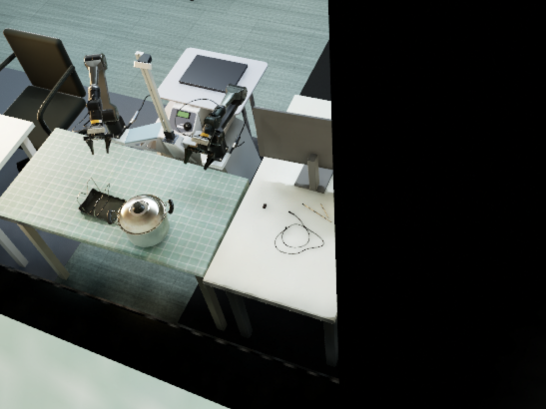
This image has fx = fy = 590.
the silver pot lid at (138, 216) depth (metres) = 2.6
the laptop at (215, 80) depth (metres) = 3.2
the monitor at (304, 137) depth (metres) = 2.6
